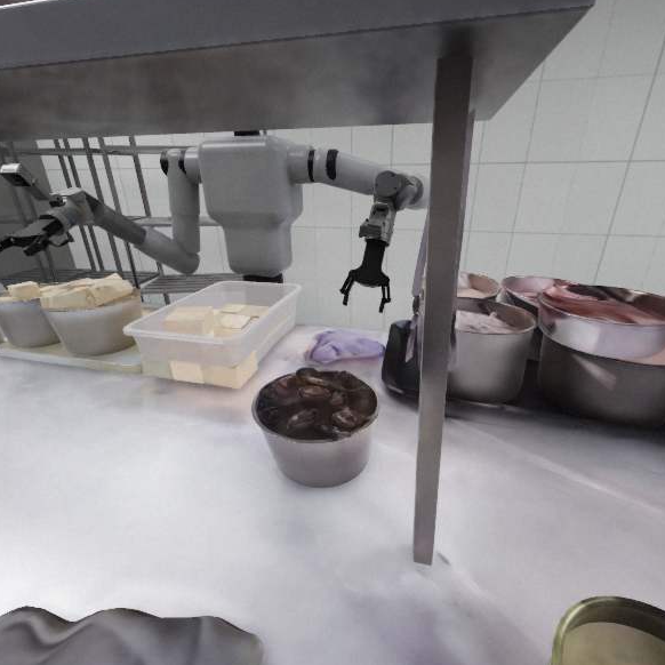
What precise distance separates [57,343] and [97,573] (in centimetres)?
63.5

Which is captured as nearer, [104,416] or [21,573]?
[21,573]

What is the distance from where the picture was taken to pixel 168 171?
106.5 centimetres

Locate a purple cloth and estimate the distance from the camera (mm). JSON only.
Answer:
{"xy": [315, 351], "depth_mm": 803}

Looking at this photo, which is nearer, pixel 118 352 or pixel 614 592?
pixel 614 592

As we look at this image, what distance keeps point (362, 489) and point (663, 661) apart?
291mm

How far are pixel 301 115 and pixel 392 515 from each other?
1.557 feet

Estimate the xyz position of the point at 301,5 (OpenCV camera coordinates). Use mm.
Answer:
(-15, -158, 171)

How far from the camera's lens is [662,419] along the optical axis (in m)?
0.525

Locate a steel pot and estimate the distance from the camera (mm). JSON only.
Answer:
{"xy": [605, 333], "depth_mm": 478}

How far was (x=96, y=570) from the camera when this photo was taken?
0.368 metres

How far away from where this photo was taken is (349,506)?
42.9 centimetres

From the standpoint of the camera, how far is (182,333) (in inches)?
25.99

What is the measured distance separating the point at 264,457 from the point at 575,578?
0.385 meters

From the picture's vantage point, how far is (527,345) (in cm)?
57.6

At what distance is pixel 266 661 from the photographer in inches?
11.58

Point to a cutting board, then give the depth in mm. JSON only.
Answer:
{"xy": [48, 355], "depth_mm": 777}

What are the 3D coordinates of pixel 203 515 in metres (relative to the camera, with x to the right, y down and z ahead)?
(-0.153, 0.220, 0.424)

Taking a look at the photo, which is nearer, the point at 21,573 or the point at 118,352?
the point at 21,573

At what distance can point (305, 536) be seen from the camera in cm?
39.5

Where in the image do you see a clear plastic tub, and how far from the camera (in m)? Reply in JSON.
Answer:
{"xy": [262, 338], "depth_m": 0.753}

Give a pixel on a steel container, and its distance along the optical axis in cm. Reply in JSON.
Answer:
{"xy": [632, 615], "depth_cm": 22.8}
